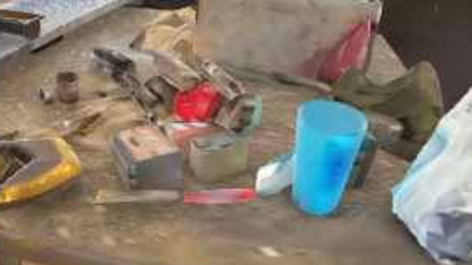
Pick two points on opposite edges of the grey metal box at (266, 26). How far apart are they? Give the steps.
Actual span: about 28.6 cm
Edges: (195, 19), (374, 39)
Span in the image = sqrt((374 - 195)^2 + (39 - 19)^2) = 180 px
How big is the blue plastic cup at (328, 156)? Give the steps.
Actual span: about 11.5 cm
Edges: (324, 213), (333, 100)
Span in the image = sqrt((333 - 324)^2 + (213 - 100)^2) = 113 px
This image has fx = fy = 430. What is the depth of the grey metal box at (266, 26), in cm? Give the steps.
Depth = focal length * actual span / span in the image = 430 * 28.6 / 180 = 68.3 cm
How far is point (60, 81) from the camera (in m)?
0.564
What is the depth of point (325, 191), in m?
0.397
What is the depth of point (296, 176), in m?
0.414
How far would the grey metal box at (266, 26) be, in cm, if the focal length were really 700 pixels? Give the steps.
Depth = focal length * actual span / span in the image = 700 * 28.6 / 180 = 111.2 cm
